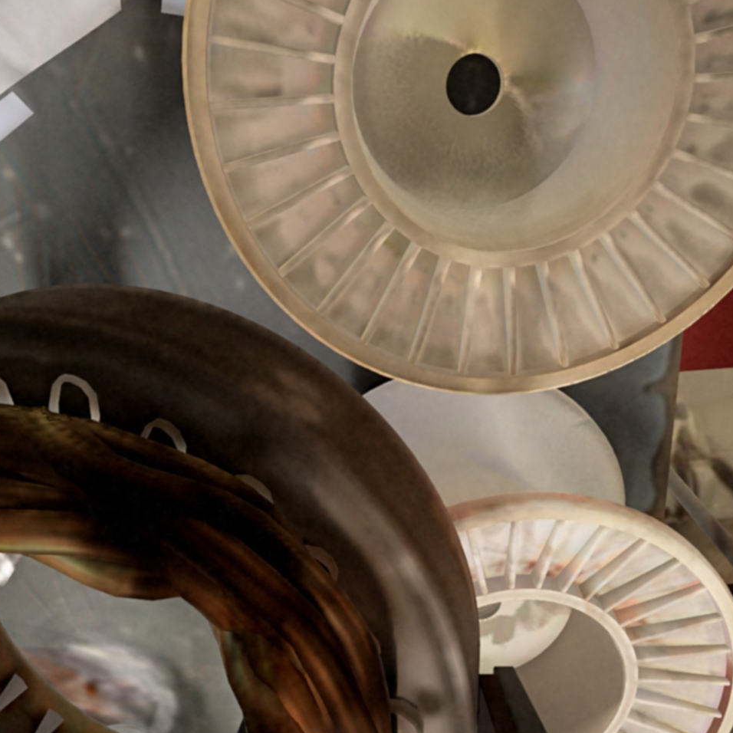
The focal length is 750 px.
Between the point at (491, 653) and the point at (126, 493), the nearer to the camera turns out to be the point at (126, 493).
Of the point at (376, 246) and the white rectangular scrap seen at (15, 113), the camera is closer to the point at (376, 246).
The distance from the camera to the point at (364, 672) is ninety-eight millimetres.
In this image, the depth of the point at (490, 355) is roughly one hundred seventy-eight millimetres.
Comparing the point at (412, 415) and the point at (197, 586), the more distant object is the point at (412, 415).
